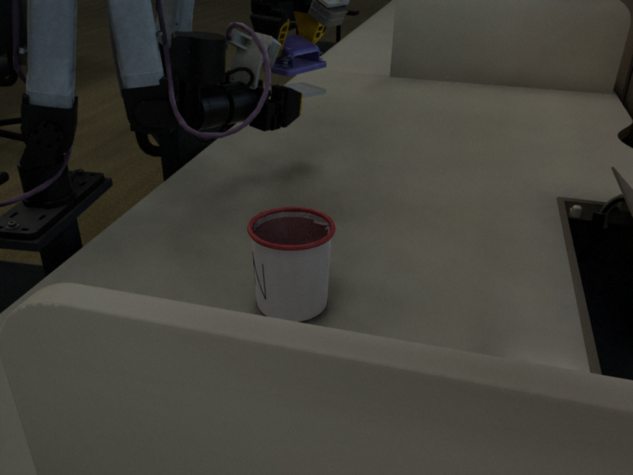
farther from viewpoint the cup at [277, 256] vs the purple hole punch at [303, 62] = the purple hole punch
camera-to-spot at [425, 302] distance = 671 mm
direct distance the purple hole punch at [303, 62]–the spot at [329, 149] = 190 mm
larger camera distance the spot at [329, 149] or the spot at [348, 254] = the spot at [329, 149]
the spot at [140, 454] camera depth = 321 mm
the spot at [603, 291] range from camera = 890 mm
the spot at [465, 124] behind the spot at [307, 203] (depth) = 347 mm
